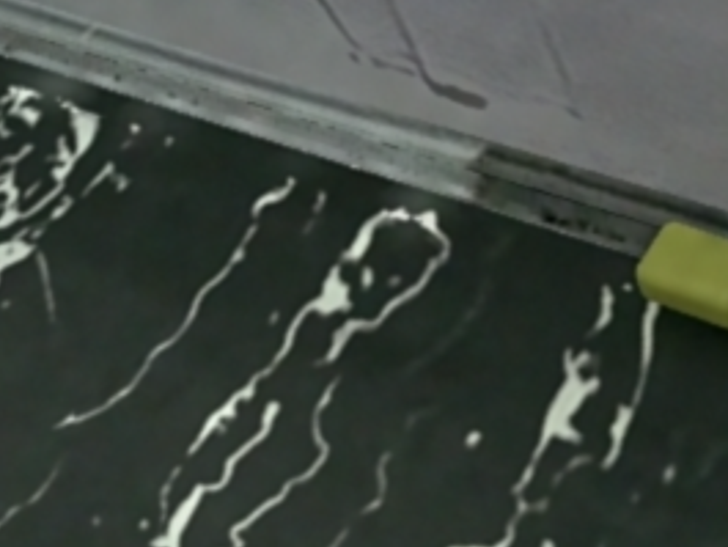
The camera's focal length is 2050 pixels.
How far is point [160, 215] located from point [26, 103] in centimetres? Leave out the unit.
6.1

Can you tell how much farther the camera is from point [160, 215] than from point [699, 237] in centimetres? Leave out the unit.
6.6

Tell me the distance from the viewpoint to point [92, 270]. (Unit: centimetres) Leave out the unit.
48.2

Is point [26, 103] nearer the camera than point [353, 529] is? (Y/N)
N

distance camera point [646, 155]
(Unit: centimetres) Leave out the unit.
46.5

distance camera point [273, 155]
(Unit: centimetres) Leave out the unit.
48.6

